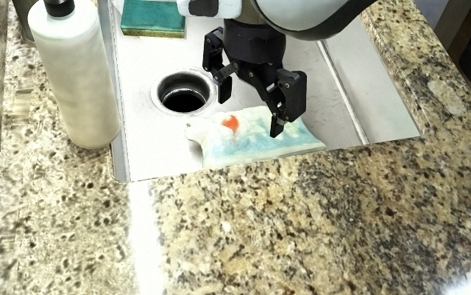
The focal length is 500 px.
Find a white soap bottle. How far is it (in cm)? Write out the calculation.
Position in the image: (71, 69)
Opposite edges: (47, 78), (108, 65)
Size in the image = √((108 − 47)² + (78 − 65)²) = 62 px
True size ≈ 6.0 cm
Distance = focal length × true size ÷ size in the image = 500 × 6.0 ÷ 62 = 48.4 cm
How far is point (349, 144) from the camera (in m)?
0.799
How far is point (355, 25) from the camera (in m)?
0.779
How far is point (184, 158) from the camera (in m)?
0.770
